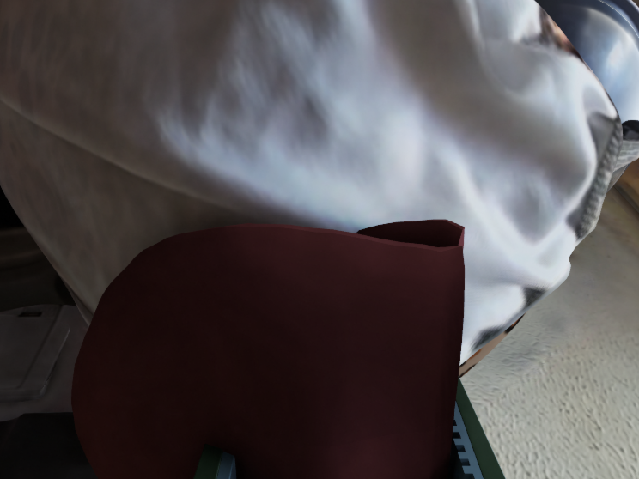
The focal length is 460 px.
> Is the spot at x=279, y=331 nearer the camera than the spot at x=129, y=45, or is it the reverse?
spot at x=279, y=331
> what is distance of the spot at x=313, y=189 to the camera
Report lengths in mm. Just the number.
134
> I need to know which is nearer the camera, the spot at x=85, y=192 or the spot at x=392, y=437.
spot at x=392, y=437
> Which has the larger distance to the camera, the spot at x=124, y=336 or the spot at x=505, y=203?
spot at x=505, y=203
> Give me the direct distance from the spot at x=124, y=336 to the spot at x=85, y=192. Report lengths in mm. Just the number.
70
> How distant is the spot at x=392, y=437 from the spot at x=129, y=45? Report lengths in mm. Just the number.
132
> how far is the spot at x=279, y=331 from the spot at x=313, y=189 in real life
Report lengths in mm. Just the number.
48
